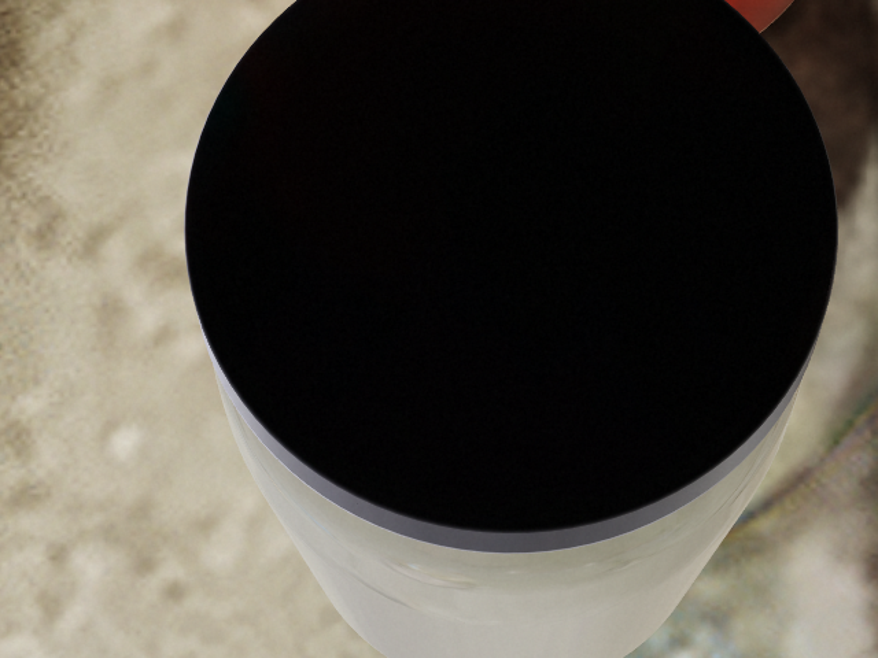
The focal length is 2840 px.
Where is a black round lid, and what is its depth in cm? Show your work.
Position in the image: (586, 337)
Endpoints: (188, 276), (833, 276)
Size in pixels = 833 - 188 = 645 px
Actual size: about 11.2 cm
Depth = focal length * actual size / size in pixels = 2840 * 11.2 / 645 = 49.3 cm
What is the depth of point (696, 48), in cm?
50.7
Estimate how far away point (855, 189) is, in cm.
68.9
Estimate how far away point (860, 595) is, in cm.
65.4
